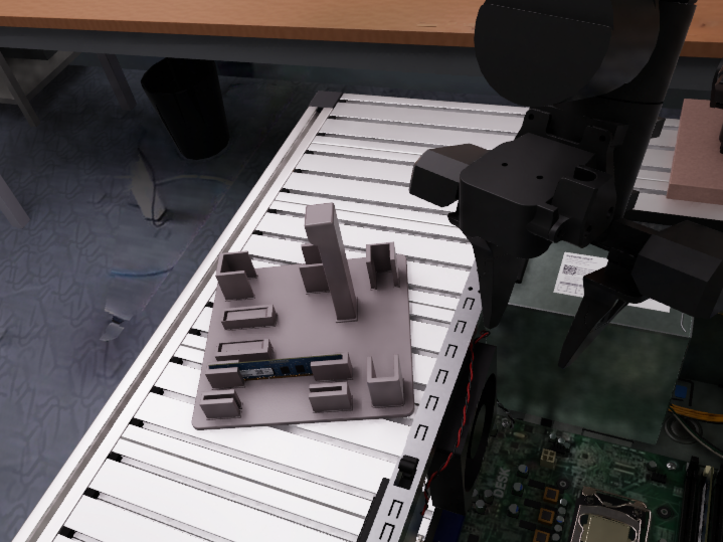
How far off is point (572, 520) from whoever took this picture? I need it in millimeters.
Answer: 551 millimeters
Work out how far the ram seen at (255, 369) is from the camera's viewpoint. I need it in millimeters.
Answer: 689 millimeters
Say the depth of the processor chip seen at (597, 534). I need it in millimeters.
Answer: 537 millimeters
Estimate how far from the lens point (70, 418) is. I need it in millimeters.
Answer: 1670 millimeters
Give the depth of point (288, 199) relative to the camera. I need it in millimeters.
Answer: 900 millimeters
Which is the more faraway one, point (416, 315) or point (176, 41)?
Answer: point (176, 41)
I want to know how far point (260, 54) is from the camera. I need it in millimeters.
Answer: 1351 millimeters
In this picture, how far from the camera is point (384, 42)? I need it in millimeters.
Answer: 1218 millimeters
